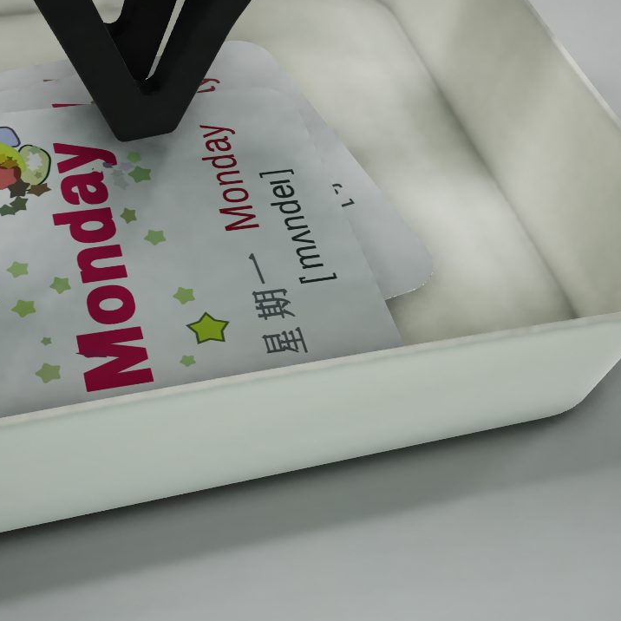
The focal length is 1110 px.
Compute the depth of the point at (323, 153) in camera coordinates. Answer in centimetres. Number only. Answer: 27.4
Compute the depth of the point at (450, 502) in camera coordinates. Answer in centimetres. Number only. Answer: 23.1
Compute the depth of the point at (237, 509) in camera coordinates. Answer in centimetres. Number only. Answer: 22.5
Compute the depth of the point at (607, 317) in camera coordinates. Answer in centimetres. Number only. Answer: 21.0
